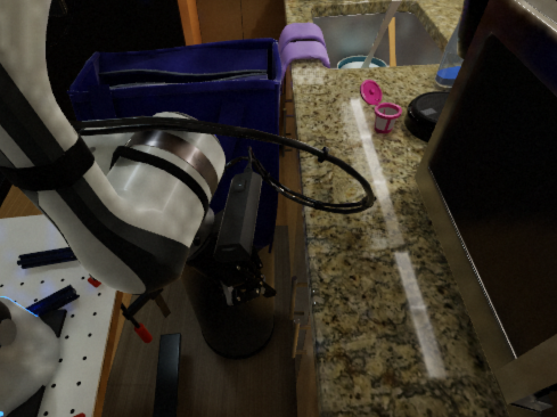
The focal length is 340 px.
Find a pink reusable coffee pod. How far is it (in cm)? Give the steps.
Location: (368, 89)
Edges: (360, 91), (393, 125)
Size in the image = sqrt((393 - 360)^2 + (125 - 91)^2) = 47 px
True size ≈ 9.5 cm
Depth = focal length * true size / size in the image = 340 * 9.5 / 47 = 68.7 cm
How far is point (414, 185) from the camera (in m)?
0.586
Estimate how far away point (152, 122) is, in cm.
29.2
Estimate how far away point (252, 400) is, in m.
1.239
